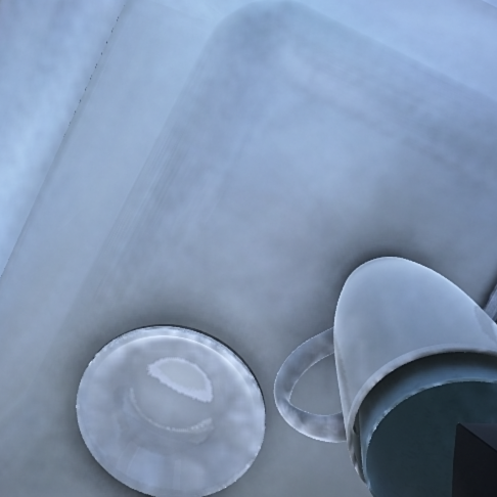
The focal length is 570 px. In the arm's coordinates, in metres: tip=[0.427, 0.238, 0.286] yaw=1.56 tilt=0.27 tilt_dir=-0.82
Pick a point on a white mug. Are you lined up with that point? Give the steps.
White mug: pixel (383, 333)
Where the gripper would land: (257, 147)
Error right in the image ~ 0.071 m
Error up in the image ~ -0.073 m
Image right, in the arm's axes = (cos(yaw), sin(yaw)) = (cos(1.56), sin(1.56)) = (0.011, 1.000)
Image up, in the arm's axes = (-sin(yaw), cos(yaw)) = (-1.000, 0.011)
Move = error right * image right + error up * image up = 0.071 * (0.011, 1.000) + (-0.073) * (-1.000, 0.011) = (0.074, 0.070) m
Goal = tip + move = (0.427, 0.238) + (0.074, 0.070) = (0.501, 0.308) m
Length of the move = sqrt(0.074**2 + 0.070**2) = 0.102 m
Lined up (within 0.02 m)? 0.102 >= 0.02, so no
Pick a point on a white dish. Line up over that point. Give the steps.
White dish: pixel (199, 439)
Where the gripper would land: (257, 147)
Error right in the image ~ -0.035 m
Error up in the image ~ -0.227 m
Image right, in the arm's axes = (cos(yaw), sin(yaw)) = (cos(1.56), sin(1.56)) = (0.011, 1.000)
Image up, in the arm's axes = (-sin(yaw), cos(yaw)) = (-1.000, 0.011)
Move = error right * image right + error up * image up = -0.035 * (0.011, 1.000) + (-0.227) * (-1.000, 0.011) = (0.227, -0.037) m
Goal = tip + move = (0.427, 0.238) + (0.227, -0.037) = (0.654, 0.201) m
Length of the move = sqrt(0.227**2 + (-0.037)**2) = 0.230 m
Lined up to begin with (within 0.02 m)? 0.230 >= 0.02, so no
